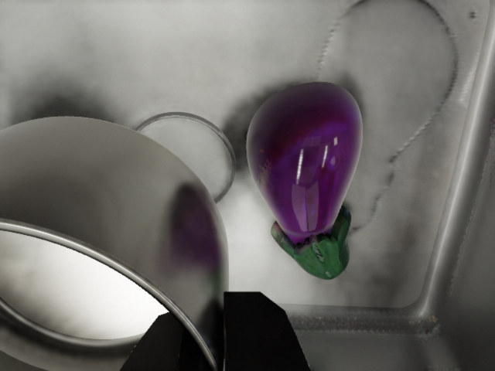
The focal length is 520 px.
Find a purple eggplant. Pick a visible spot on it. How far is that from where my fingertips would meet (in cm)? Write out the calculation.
Where the fingertips would meet: at (216, 333), depth ≈ 12.9 cm
Purple eggplant: at (300, 186), depth ≈ 16.6 cm
Ahead = object depth − fingertip depth = 16.6 − 12.9 = 3.7 cm
Right of the fingertips ≈ 2.5 cm
Down from the fingertips ≈ -3.6 cm
Total distance = √(ahead² + right² + down²) = √(3.7² + 2.5² + (-3.6)²) = 5.7 cm
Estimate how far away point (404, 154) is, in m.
0.186
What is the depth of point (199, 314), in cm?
10.8
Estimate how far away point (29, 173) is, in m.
0.109
